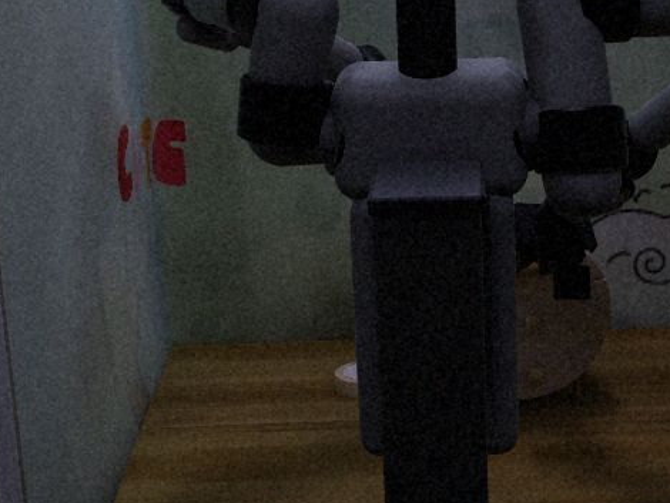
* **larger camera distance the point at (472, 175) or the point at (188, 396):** The point at (188, 396)
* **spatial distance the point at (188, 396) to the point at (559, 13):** 0.93 m
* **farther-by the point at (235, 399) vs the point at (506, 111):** 0.67 m
